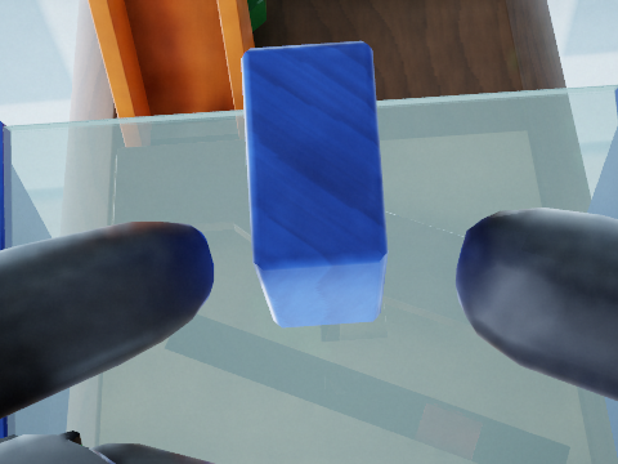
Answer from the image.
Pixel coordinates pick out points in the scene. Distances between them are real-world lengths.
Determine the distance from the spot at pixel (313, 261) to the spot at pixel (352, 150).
1.1 cm.

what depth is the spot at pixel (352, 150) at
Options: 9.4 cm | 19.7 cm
9.4 cm

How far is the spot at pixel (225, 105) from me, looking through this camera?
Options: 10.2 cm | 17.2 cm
17.2 cm

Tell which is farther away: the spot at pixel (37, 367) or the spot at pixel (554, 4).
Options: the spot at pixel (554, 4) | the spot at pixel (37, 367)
the spot at pixel (554, 4)

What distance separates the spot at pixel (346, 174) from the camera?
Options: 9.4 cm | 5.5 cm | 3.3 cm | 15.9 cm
9.4 cm

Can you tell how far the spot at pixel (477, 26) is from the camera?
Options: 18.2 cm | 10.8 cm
18.2 cm

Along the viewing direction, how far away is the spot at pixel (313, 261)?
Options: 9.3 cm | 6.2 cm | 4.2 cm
9.3 cm

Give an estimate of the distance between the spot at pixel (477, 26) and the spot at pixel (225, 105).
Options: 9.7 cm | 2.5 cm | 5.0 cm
5.0 cm

